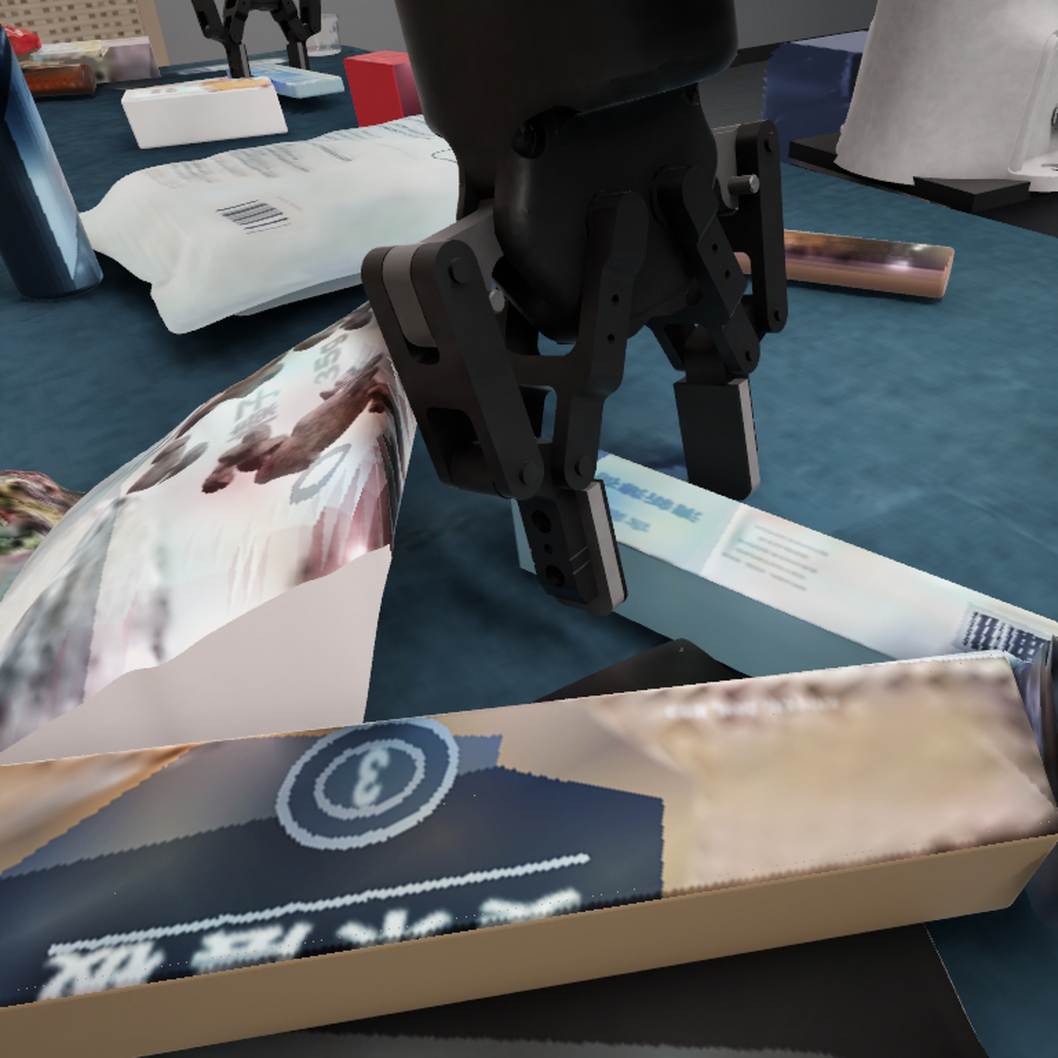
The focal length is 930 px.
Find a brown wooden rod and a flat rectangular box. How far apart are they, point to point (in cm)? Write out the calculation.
Brown wooden rod: pixel (882, 265), depth: about 45.1 cm
Flat rectangular box: pixel (284, 84), depth: about 89.9 cm
Difference across the image: about 50.5 cm
Depth difference = 89.9 - 45.1 = 44.8 cm
Distance = sqrt(difference across the image^2 + depth difference^2) = sqrt(50.5^2 + 44.8^2) = 67.5 cm
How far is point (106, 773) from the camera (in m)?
0.168
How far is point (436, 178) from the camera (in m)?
0.523
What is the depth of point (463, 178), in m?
0.208
